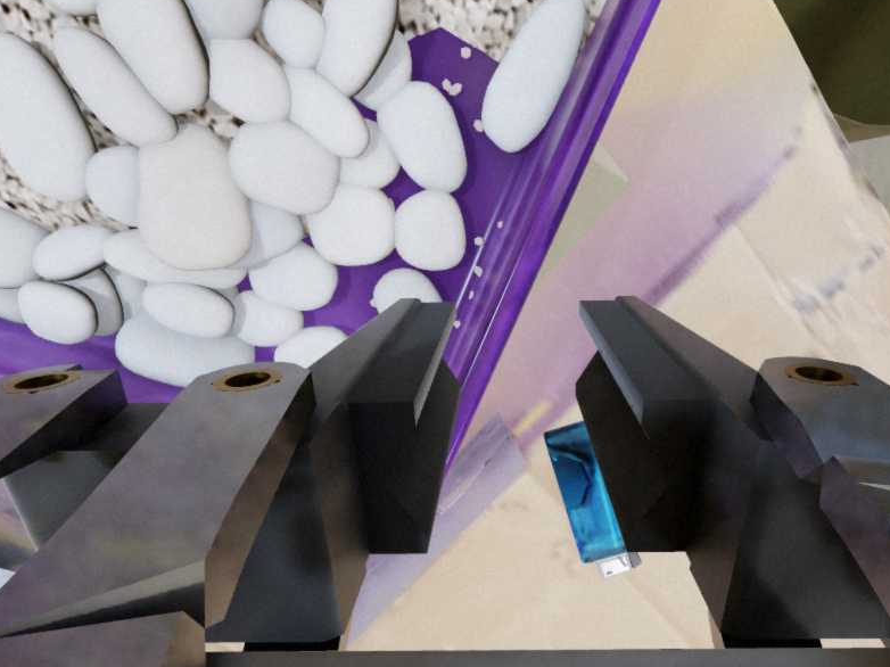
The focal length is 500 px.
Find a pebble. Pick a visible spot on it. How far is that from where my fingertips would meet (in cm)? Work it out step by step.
Where the fingertips would meet: at (518, 351), depth ≈ 10.9 cm
Pebble: at (186, 212), depth ≈ 15.4 cm
Forward = object depth − fingertip depth = 15.4 − 10.9 = 4.5 cm
Right of the fingertips ≈ -10.1 cm
Down from the fingertips ≈ -4.7 cm
Distance = √(forward² + right² + down²) = √(4.5² + (-10.1)² + (-4.7)²) = 12.0 cm
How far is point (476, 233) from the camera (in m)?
0.19
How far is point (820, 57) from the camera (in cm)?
57.0
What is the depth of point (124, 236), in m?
0.17
